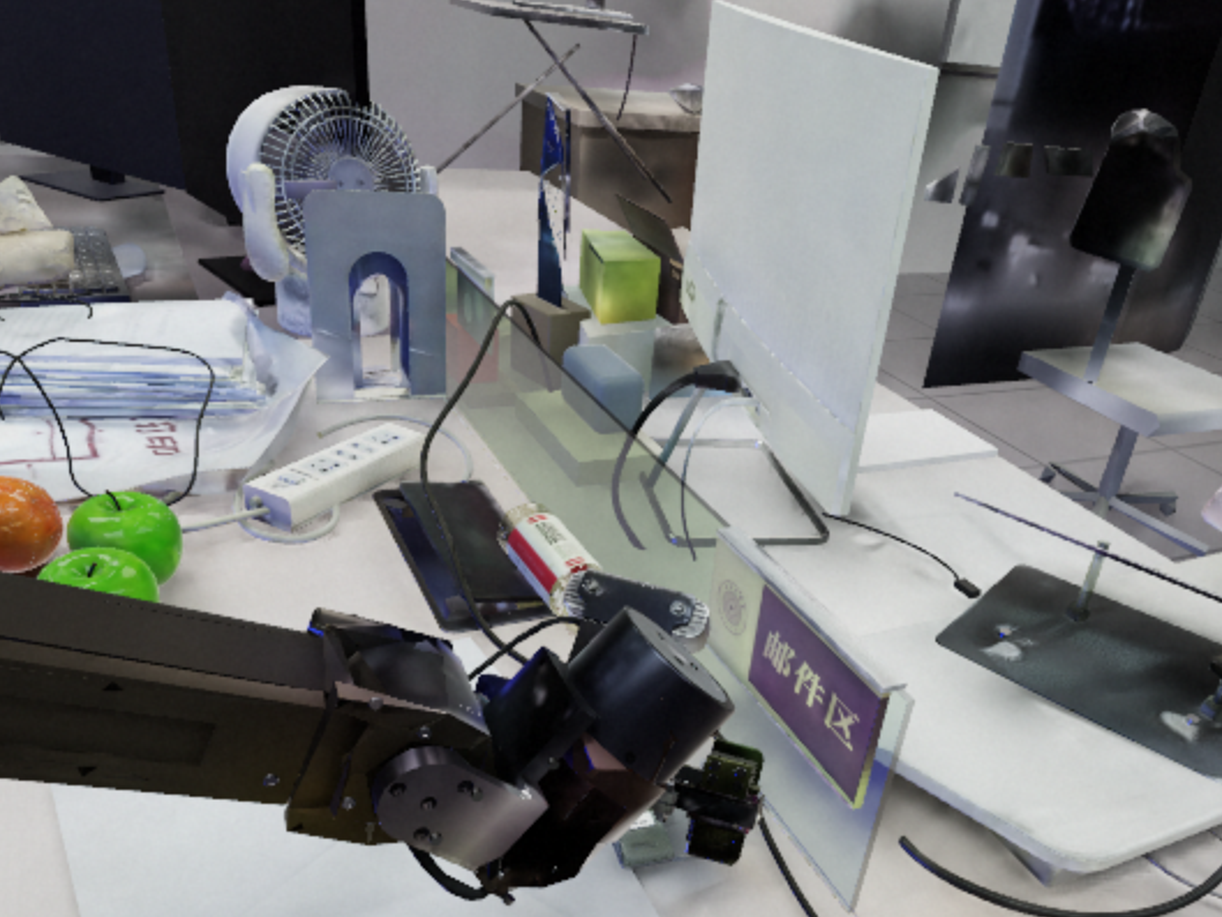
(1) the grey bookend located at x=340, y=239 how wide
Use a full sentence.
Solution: The grey bookend located at x=340, y=239 is roughly 14.9 centimetres across.
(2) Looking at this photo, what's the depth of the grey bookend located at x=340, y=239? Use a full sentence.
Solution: Seen from the camera, the grey bookend located at x=340, y=239 lies at a depth of 111.5 centimetres.
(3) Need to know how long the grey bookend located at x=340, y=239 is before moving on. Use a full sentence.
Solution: The span of the grey bookend located at x=340, y=239 along its longest direction is 24.0 centimetres.
